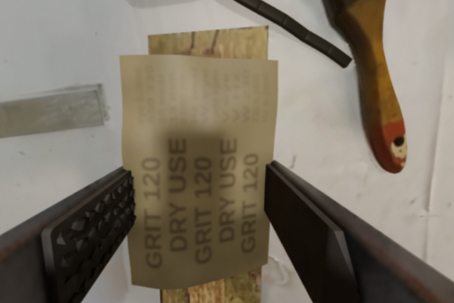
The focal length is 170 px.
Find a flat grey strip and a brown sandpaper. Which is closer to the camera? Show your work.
Flat grey strip: at (17, 112), depth ~ 12.9 cm
Brown sandpaper: at (189, 236), depth ~ 7.6 cm
Depths: 7.6 < 12.9
Closer to the camera: brown sandpaper
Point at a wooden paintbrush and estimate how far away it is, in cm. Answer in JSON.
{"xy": [384, 125], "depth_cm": 12.0}
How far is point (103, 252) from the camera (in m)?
0.05
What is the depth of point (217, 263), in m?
0.08
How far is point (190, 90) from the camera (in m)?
0.07
